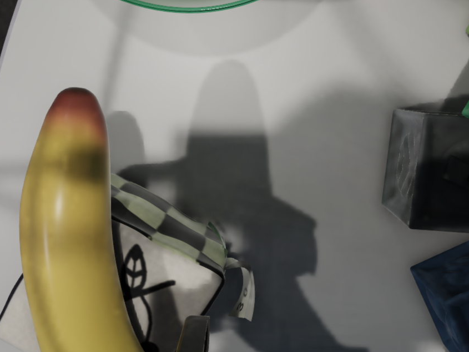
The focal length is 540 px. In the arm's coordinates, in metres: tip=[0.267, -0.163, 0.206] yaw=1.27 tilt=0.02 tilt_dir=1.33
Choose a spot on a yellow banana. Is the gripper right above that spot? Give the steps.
Yellow banana: pixel (69, 304)
Going straight down, the gripper lands at: (291, 220)
Error right in the image ≈ -0.095 m
Error up in the image ≈ -0.010 m
Image right, in the arm's axes = (cos(yaw), sin(yaw)) = (cos(1.27), sin(1.27)) = (0.296, 0.955)
Image up, in the arm's axes = (-sin(yaw), cos(yaw)) = (-0.955, 0.296)
Move = error right × image right + error up × image up = -0.095 × (0.296, 0.955) + (-0.010) × (-0.955, 0.296) = (-0.019, -0.094) m
New position = tip + move = (0.267, -0.163) + (-0.019, -0.094) = (0.248, -0.257) m
Length of the move = √((-0.019)² + (-0.094)²) = 0.096 m
Lined up (within 0.02 m)? 0.096 ≥ 0.02, so no
